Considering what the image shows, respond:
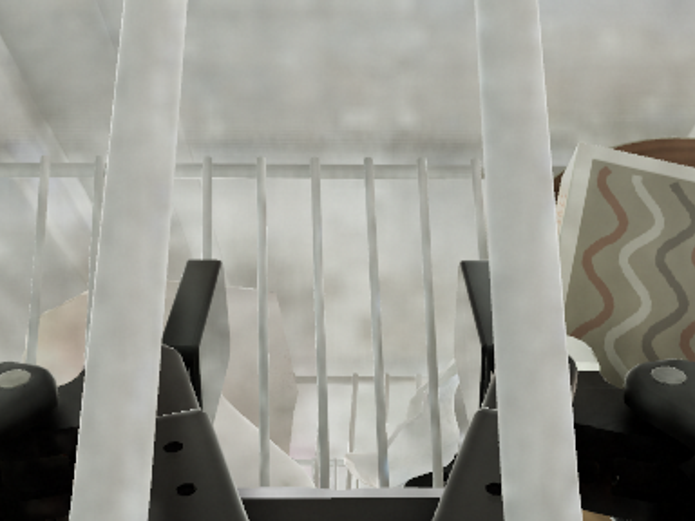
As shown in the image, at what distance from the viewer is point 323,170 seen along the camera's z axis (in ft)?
0.81

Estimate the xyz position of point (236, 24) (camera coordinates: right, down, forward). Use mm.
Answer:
(-23, -48, 204)

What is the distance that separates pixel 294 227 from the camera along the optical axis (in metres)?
0.30

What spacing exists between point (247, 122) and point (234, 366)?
0.11 metres

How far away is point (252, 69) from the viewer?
0.22 metres

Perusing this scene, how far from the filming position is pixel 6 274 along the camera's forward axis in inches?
12.90

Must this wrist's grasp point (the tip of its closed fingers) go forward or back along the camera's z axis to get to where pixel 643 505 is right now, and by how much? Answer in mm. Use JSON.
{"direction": "back", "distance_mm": 51}

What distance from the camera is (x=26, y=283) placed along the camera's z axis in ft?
1.10

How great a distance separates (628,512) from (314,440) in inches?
17.61

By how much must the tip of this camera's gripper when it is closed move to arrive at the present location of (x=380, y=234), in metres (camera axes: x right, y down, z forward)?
(0.011, -0.016, 0.105)

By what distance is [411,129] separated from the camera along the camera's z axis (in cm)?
24.4

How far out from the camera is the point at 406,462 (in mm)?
292

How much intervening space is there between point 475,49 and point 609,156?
3.6cm

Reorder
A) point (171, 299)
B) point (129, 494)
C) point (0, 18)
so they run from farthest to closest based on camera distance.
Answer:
point (171, 299) > point (0, 18) > point (129, 494)

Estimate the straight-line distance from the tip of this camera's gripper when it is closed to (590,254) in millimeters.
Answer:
50

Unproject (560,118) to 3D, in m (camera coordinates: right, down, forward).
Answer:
(0.051, -0.034, 0.239)

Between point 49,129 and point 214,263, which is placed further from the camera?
point 49,129

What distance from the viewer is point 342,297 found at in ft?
1.17

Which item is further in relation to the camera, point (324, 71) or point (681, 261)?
point (324, 71)

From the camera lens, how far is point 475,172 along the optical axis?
24.5cm

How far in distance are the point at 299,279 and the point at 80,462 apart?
0.31 meters

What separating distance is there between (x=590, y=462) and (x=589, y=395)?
10 mm

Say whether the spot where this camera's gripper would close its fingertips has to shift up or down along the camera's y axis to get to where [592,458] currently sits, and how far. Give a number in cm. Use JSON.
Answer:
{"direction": "down", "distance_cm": 2.2}

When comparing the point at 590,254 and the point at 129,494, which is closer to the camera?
the point at 129,494

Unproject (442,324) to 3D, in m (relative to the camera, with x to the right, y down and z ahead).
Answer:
(0.037, 0.025, 0.386)

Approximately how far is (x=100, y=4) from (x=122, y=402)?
190 millimetres

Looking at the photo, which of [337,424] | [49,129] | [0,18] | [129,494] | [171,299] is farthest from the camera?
[337,424]
